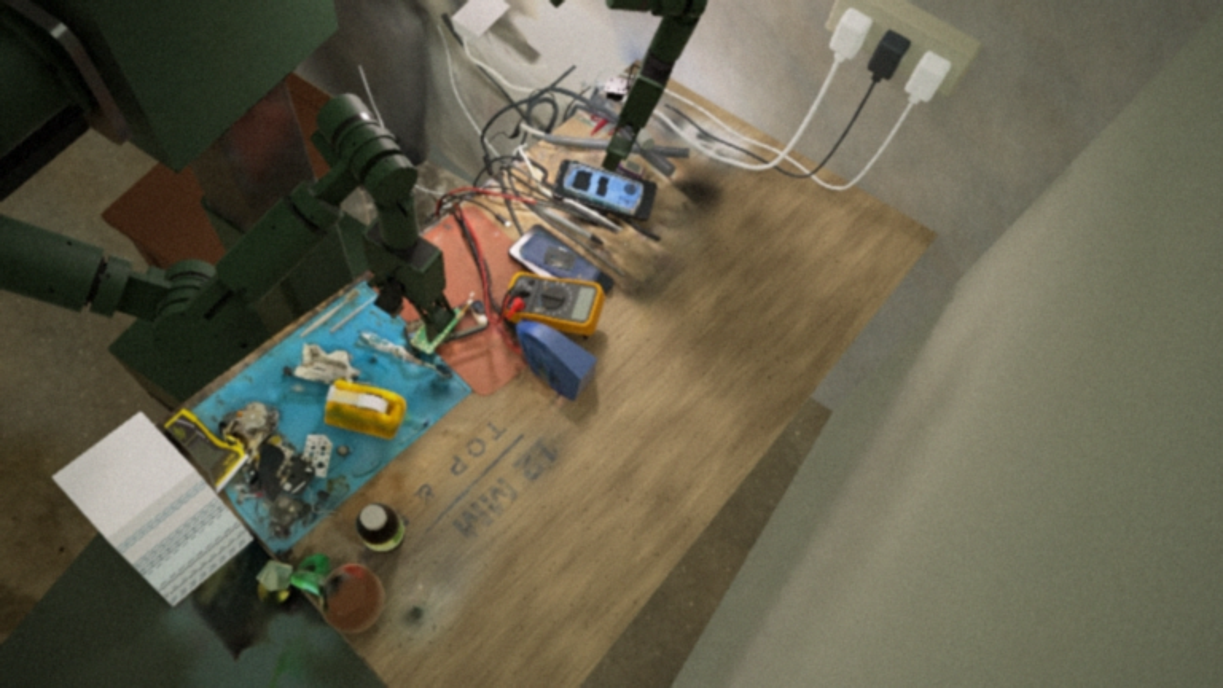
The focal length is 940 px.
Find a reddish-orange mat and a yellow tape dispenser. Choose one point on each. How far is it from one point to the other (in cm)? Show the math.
Reddish-orange mat: pixel (483, 351), depth ~ 140.9 cm
Yellow tape dispenser: pixel (376, 408), depth ~ 129.2 cm
Offset in the image plane ~ 15.3 cm
Depth offset = 140.9 - 129.2 = 11.7 cm
Total distance = sqrt(offset in the image plane**2 + depth offset**2) = sqrt(15.3**2 + 11.7**2) = 19.3 cm
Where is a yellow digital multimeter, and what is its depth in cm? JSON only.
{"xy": [567, 297], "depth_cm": 139.1}
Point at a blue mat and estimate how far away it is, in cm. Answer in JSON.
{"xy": [303, 416], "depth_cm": 133.6}
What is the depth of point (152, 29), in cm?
97.5
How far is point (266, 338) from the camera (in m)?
1.958
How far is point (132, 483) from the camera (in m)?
1.165
